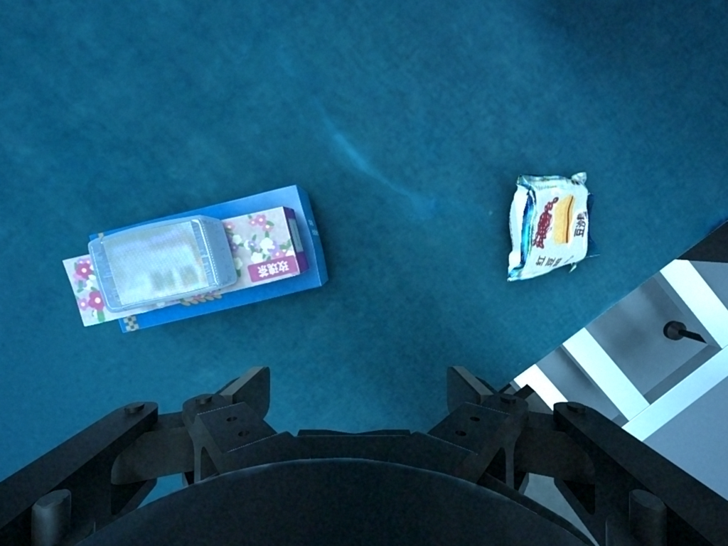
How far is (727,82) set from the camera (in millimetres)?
309

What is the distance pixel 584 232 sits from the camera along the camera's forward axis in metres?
0.299

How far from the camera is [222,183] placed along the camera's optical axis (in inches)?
12.71

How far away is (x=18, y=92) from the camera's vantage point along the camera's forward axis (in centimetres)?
31.3

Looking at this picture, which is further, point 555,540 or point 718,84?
point 718,84

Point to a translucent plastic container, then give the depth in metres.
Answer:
(175, 255), 0.210 metres

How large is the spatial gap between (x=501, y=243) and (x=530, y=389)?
171 mm

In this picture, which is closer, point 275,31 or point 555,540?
point 555,540

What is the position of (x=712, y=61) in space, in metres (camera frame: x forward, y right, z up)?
(0.307, 0.363, 0.220)

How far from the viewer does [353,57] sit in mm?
308

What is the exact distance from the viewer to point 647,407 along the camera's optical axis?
0.909 metres

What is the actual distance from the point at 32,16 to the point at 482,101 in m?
0.475

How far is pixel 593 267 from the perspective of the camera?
0.331 m

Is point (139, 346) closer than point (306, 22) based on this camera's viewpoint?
No

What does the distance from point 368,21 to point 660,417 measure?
1303 mm

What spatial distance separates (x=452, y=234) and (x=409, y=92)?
0.514 ft

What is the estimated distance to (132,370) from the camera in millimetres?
347

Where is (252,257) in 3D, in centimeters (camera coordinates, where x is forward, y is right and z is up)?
(24.4, -9.3, 1.3)

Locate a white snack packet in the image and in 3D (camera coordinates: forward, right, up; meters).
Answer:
(558,211), at (0.287, 0.189, 0.060)
